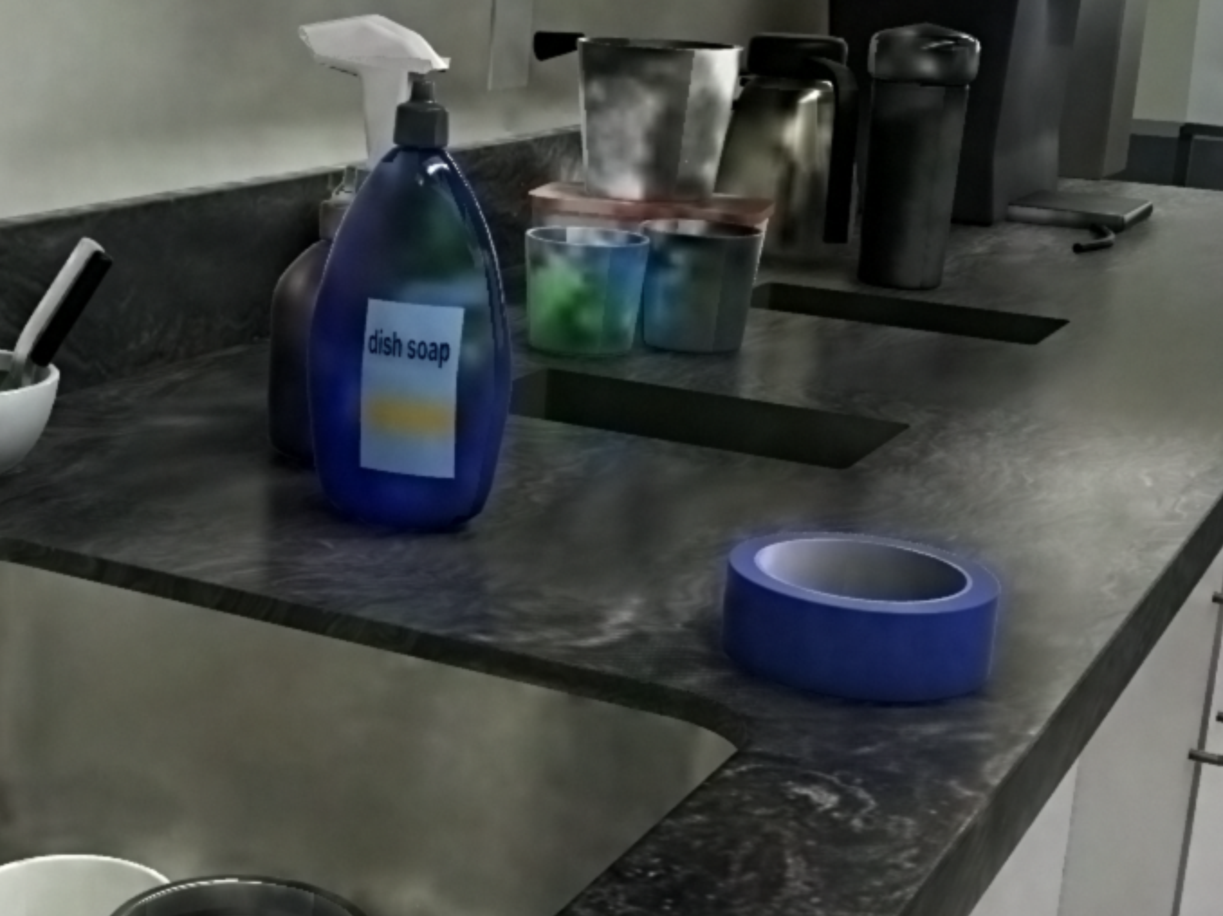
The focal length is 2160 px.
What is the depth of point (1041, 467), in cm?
118.4
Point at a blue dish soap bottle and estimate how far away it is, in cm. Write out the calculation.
Position in the image: (401, 388)
Edge pixels: (409, 99), (409, 528)
Apparent size = 528 − 99 = 429 px
Real size ≈ 19.8 cm
Depth = focal length × real size ÷ apparent size = 2160 × 19.8 ÷ 429 = 99.7 cm
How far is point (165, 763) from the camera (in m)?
0.96
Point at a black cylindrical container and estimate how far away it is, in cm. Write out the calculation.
Position in the image: (919, 96)
Edge pixels: (911, 290), (925, 23)
Apparent size = √((925 − 911)² + (290 − 23)²) = 267 px
Real size ≈ 21.0 cm
Depth = focal length × real size ÷ apparent size = 2160 × 21.0 ÷ 267 = 169.9 cm
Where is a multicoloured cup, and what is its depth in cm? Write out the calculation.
Position in the image: (581, 291)
Edge pixels: (526, 292), (640, 292)
Apparent size = 640 − 526 = 114 px
Real size ≈ 7.5 cm
Depth = focal length × real size ÷ apparent size = 2160 × 7.5 ÷ 114 = 142.1 cm
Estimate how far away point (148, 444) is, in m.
1.15
